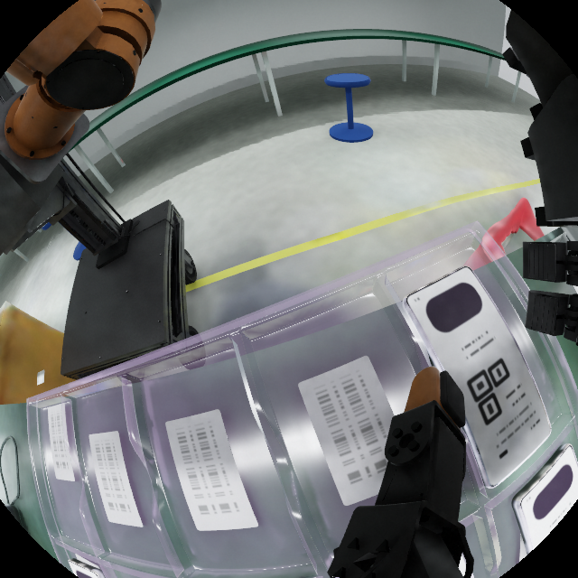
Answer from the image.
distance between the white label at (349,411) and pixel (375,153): 1.690 m
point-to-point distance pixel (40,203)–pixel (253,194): 1.180 m
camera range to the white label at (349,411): 0.124 m
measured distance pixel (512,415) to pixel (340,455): 0.108 m
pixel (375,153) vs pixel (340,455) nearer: pixel (340,455)
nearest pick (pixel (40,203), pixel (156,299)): pixel (40,203)
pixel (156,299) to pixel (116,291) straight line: 0.212 m
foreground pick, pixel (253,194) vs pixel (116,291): pixel (116,291)
